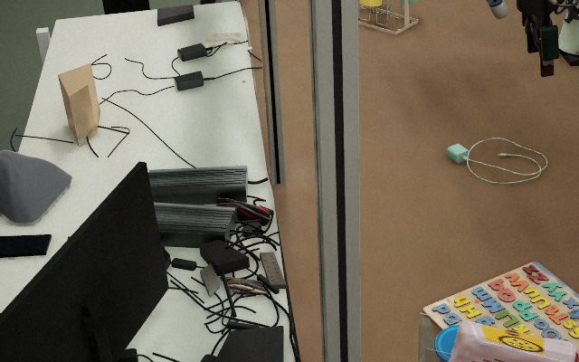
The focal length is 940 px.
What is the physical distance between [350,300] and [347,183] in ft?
0.514

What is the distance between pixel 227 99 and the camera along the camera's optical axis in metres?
2.746

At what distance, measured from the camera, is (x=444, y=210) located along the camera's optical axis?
221.0 cm

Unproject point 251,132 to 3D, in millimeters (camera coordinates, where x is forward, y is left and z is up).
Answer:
(2576, 103, 133)

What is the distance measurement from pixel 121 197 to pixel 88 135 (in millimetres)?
957

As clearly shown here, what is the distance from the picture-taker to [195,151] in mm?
2507

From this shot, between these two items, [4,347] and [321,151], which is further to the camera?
[4,347]

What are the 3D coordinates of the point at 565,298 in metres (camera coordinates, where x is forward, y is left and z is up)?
(1.915, -0.564, -0.239)

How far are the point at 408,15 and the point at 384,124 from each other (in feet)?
2.099

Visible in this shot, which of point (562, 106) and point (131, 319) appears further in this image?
point (562, 106)

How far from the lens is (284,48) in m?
2.997

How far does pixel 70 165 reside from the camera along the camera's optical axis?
2.481 metres

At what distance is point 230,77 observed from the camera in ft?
9.392

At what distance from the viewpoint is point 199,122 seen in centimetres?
263.7

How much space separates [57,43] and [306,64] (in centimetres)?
86.7

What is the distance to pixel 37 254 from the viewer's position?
215.1 centimetres

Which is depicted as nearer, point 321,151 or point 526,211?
point 321,151
